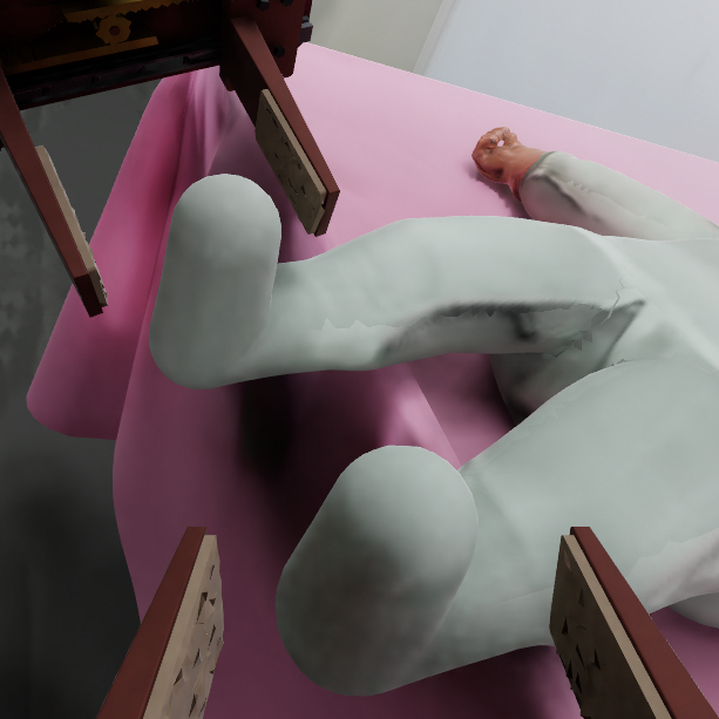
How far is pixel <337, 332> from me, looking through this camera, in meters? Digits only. 0.194
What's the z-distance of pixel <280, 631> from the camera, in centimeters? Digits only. 14.0
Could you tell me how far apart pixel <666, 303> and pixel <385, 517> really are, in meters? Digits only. 0.154
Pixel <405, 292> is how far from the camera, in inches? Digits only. 8.1
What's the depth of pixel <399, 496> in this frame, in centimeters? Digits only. 10.3
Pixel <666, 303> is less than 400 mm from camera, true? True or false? true
